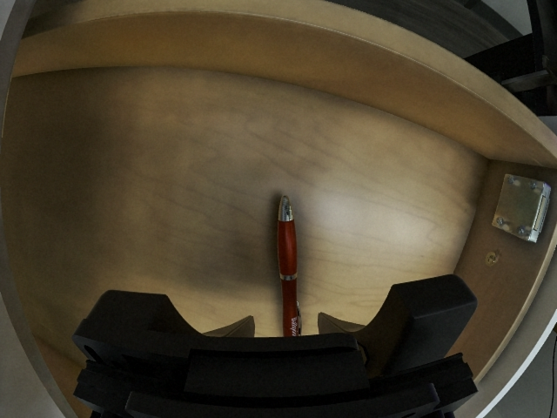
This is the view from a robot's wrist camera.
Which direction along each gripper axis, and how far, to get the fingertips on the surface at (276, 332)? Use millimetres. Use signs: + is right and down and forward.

[-7, +44, +21]

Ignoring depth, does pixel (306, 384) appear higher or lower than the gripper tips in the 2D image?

lower

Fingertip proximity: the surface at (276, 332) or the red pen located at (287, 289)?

red pen located at (287, 289)

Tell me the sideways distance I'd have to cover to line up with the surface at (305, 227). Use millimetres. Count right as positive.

+14

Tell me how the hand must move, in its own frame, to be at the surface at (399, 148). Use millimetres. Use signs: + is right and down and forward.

[+80, -101, +53]

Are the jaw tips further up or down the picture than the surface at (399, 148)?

down

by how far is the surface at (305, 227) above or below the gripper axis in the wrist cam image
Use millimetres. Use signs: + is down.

-46

